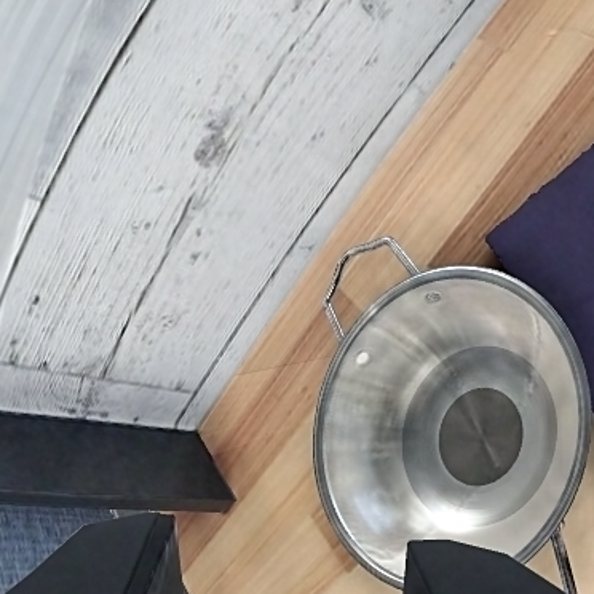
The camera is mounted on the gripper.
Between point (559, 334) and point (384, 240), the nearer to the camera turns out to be point (559, 334).
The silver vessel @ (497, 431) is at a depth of 185 millimetres.
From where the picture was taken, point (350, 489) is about 197 millimetres away.
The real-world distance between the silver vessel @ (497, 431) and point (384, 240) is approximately 73 millimetres.
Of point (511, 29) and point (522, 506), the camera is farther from point (511, 29).
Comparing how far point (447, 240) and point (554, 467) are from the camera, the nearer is point (554, 467).
